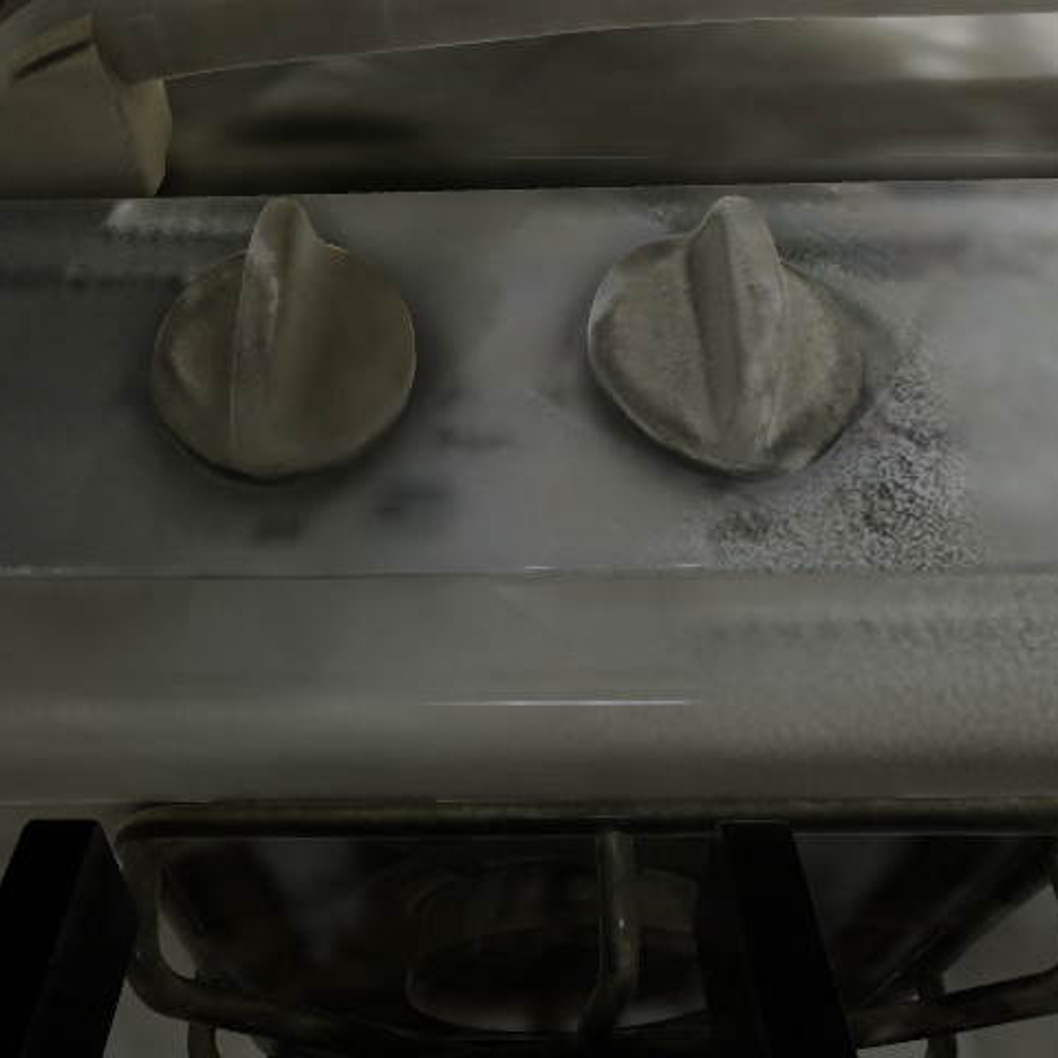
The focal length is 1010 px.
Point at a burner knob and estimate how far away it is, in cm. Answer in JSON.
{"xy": [320, 331], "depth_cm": 19.6}
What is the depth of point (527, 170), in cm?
24.9
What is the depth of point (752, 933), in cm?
9.2
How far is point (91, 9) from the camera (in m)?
0.216
